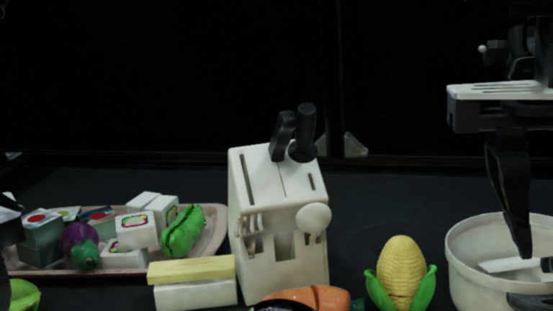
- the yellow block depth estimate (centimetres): 59.0
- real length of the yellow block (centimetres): 7.6
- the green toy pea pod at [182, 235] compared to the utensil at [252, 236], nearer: utensil
